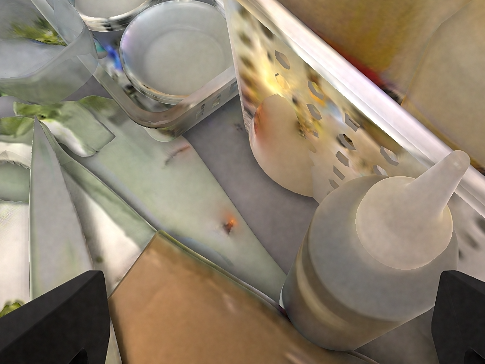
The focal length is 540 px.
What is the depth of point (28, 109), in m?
0.323
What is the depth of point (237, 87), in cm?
32.8
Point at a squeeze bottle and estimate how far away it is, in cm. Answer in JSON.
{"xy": [392, 278], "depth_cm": 16.7}
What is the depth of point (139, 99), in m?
0.340
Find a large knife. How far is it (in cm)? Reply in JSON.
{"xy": [49, 190], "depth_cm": 27.9}
